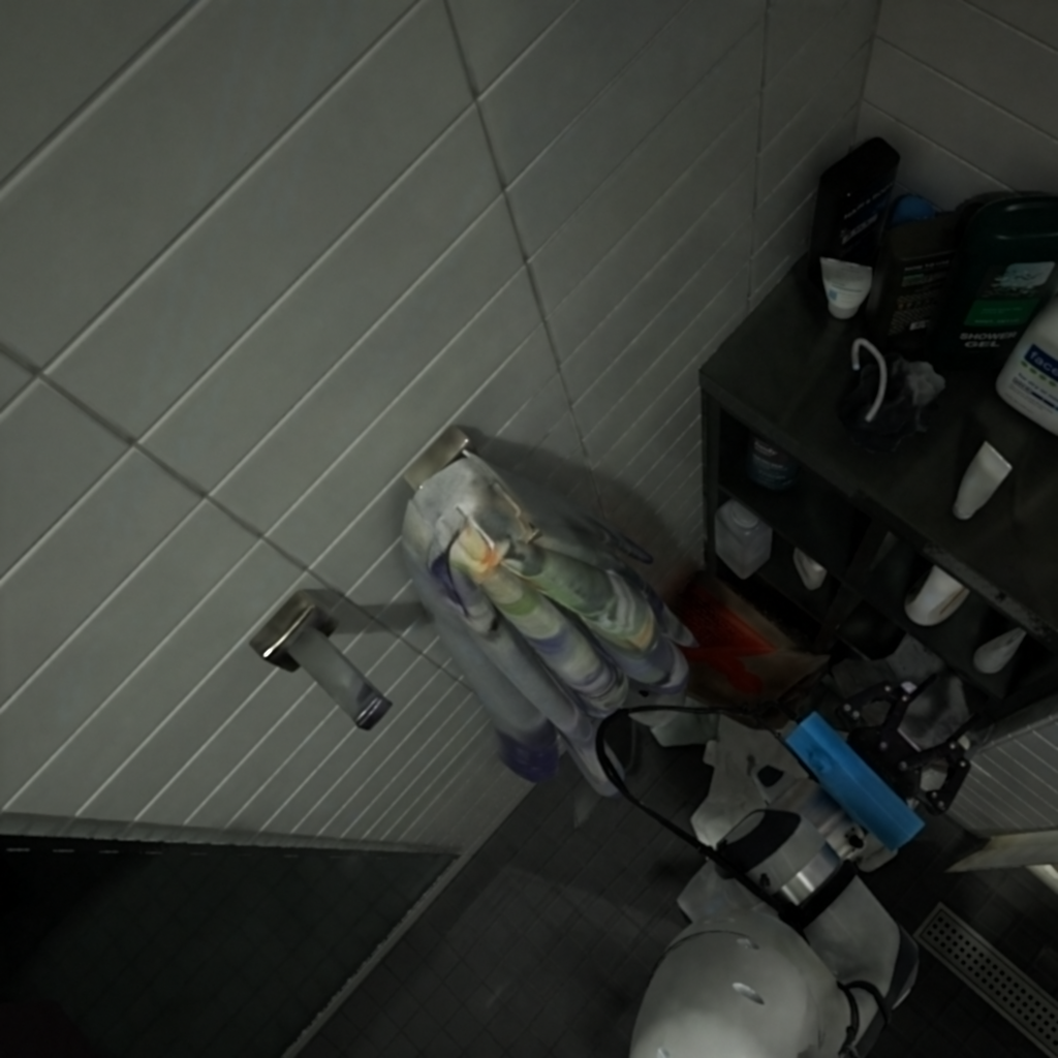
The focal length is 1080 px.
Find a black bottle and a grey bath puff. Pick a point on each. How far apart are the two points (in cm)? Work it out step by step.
Black bottle: pixel (853, 180), depth ≈ 90.1 cm
Grey bath puff: pixel (909, 405), depth ≈ 93.3 cm
Gap in the image plane ≈ 19.3 cm
Depth gap = 93.3 − 90.1 = 3.2 cm
Straight-line distance = √(gap in the image plane² + depth gap²) = √(19.3² + 3.2²) = 19.6 cm
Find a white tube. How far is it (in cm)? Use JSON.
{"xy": [995, 471], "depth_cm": 85.8}
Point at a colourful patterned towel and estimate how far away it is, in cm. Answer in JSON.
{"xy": [490, 577], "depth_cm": 70.7}
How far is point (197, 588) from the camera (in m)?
0.613
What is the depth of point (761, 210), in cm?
90.4
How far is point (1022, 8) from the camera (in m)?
0.717
